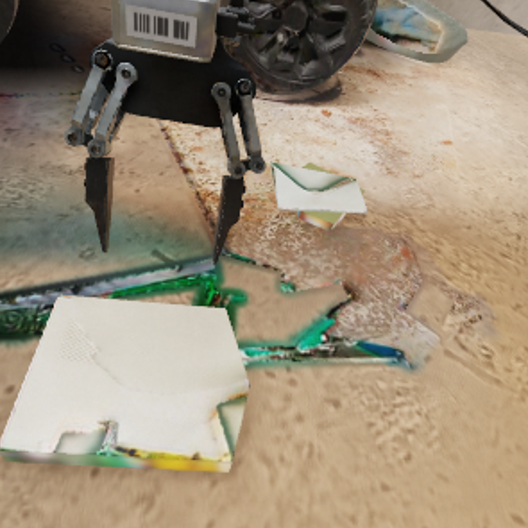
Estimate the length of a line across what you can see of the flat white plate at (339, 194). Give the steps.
Physical size ~ 12.0 cm
Opposite edges: (273, 185), (361, 194)
Size in the image = sqrt((361 - 273)**2 + (194 - 185)**2) = 88 px
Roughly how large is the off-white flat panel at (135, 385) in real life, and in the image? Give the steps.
Physical size ~ 16.6 cm
Opposite edges: (25, 377), (246, 395)
Size in the image = sqrt((246 - 25)**2 + (395 - 377)**2) = 222 px
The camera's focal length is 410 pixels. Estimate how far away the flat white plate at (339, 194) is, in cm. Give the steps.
Depth = focal length * physical size / size in the image = 410 * 12.0 / 88 = 55.9 cm
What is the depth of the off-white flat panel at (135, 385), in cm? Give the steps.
Depth = focal length * physical size / size in the image = 410 * 16.6 / 222 = 30.7 cm
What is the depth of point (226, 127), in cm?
23.8
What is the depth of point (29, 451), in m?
0.271
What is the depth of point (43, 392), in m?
0.298
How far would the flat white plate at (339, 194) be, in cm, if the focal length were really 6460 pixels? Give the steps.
Depth = focal length * physical size / size in the image = 6460 * 12.0 / 88 = 880.9 cm
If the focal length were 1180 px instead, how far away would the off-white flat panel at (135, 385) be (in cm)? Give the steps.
Depth = focal length * physical size / size in the image = 1180 * 16.6 / 222 = 88.2 cm
